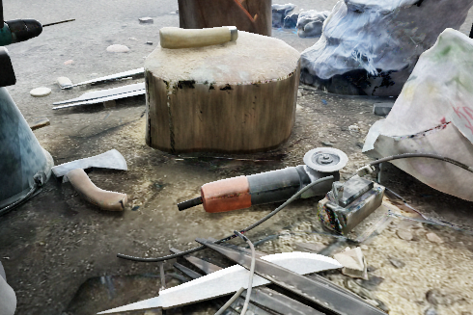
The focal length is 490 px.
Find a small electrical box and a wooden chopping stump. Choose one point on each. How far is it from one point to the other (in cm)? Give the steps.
Small electrical box: pixel (347, 207), depth: about 82.1 cm
Wooden chopping stump: pixel (219, 91), depth: about 94.9 cm
Difference in the image plane: about 31.2 cm
Depth difference = 94.9 - 82.1 = 12.8 cm
Total distance = sqrt(difference in the image plane^2 + depth difference^2) = sqrt(31.2^2 + 12.8^2) = 33.7 cm
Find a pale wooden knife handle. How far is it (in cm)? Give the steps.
Pixel: (182, 38)
Edges: (159, 38), (238, 37)
Size in the image = sqrt((238 - 159)^2 + (38 - 37)^2) = 79 px
Actual size: about 17.0 cm
Distance from the camera = focal length * actual size / size in the image = 490 * 17.0 / 79 = 105.4 cm
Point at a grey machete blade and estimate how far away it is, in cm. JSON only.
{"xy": [173, 297], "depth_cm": 67.8}
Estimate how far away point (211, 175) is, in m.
0.96
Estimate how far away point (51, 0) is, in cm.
217.9
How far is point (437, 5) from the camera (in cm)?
110.5
